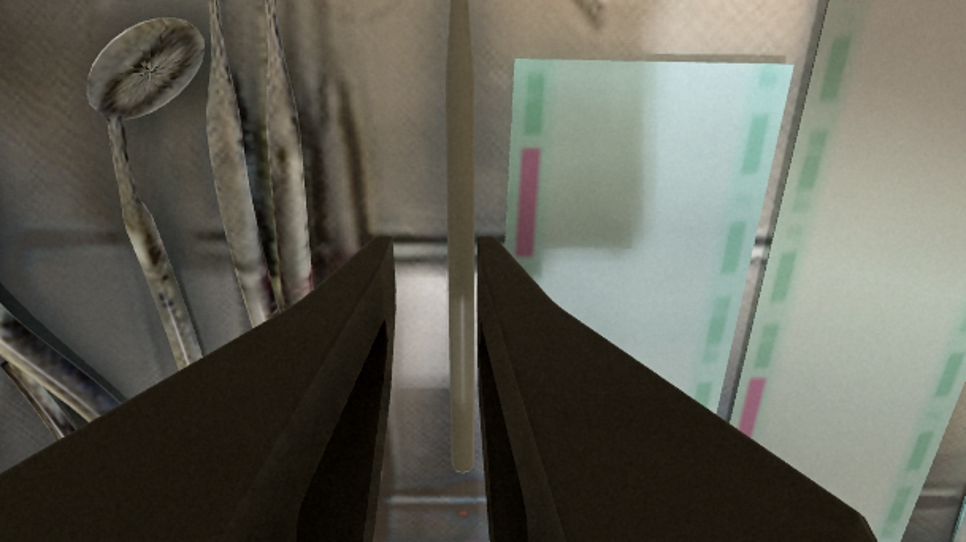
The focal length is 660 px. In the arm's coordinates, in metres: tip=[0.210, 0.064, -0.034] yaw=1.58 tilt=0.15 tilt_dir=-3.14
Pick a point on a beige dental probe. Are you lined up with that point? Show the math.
Beige dental probe: at (465, 83)
Where the gripper would land: (438, 219)
Offset right in the picture ≈ 0.005 m
Offset up in the picture ≈ 0.029 m
Picture right, in the arm's axes = (cos(yaw), sin(yaw)) = (cos(1.58), sin(1.58)) = (-0.009, 1.000)
Picture up, in the arm's axes = (-sin(yaw), cos(yaw)) = (-1.000, -0.009)
Move = offset right · picture right + offset up · picture up = 0.005 · (-0.009, 1.000) + 0.029 · (-1.000, -0.009) = (-0.029, 0.005) m
New position = tip + move = (0.210, 0.064) + (-0.029, 0.005) = (0.181, 0.069) m
Length of the move = √((-0.029)² + 0.005²) = 0.029 m
Lined up (within 0.02 m)? 0.029 ≥ 0.02, so no
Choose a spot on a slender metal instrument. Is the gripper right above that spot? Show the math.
Slender metal instrument: at (279, 99)
Where the gripper would land: (438, 219)
Offset right in the picture ≈ -0.028 m
Offset up in the picture ≈ 0.025 m
Picture right, in the arm's axes = (cos(yaw), sin(yaw)) = (cos(1.58), sin(1.58)) = (-0.009, 1.000)
Picture up, in the arm's axes = (-sin(yaw), cos(yaw)) = (-1.000, -0.009)
Move = offset right · picture right + offset up · picture up = -0.028 · (-0.009, 1.000) + 0.025 · (-1.000, -0.009) = (-0.025, -0.028) m
New position = tip + move = (0.210, 0.064) + (-0.025, -0.028) = (0.185, 0.036) m
Length of the move = √((-0.025)² + (-0.028)²) = 0.038 m
Lined up (within 0.02 m)? 0.038 ≥ 0.02, so no
